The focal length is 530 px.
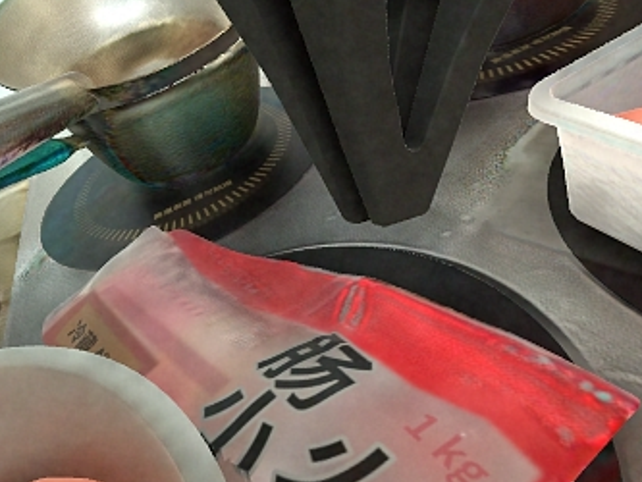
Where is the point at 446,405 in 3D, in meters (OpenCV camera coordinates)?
(0.047, 0.064, 0.197)

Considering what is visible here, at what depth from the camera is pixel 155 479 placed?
0.183 meters

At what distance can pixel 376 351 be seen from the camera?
229 mm

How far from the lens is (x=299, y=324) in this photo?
251 millimetres

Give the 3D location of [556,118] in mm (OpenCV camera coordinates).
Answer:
(107, -54, 261)

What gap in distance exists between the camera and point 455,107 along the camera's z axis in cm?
11.2

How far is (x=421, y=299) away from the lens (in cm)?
27.2

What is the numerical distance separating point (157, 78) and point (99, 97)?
0.146ft

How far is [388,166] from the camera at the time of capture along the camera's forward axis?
4.16 inches

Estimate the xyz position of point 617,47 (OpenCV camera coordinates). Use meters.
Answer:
(0.149, -0.095, 0.294)

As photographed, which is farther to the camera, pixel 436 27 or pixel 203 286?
pixel 203 286

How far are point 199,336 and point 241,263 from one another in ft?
0.257

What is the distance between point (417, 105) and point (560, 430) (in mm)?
145

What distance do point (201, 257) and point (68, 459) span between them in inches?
5.58

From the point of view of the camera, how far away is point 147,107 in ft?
1.300

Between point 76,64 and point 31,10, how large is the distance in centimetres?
5.8

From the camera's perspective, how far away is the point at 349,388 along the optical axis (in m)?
0.200

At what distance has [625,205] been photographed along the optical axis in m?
0.271

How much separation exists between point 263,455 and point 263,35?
143mm
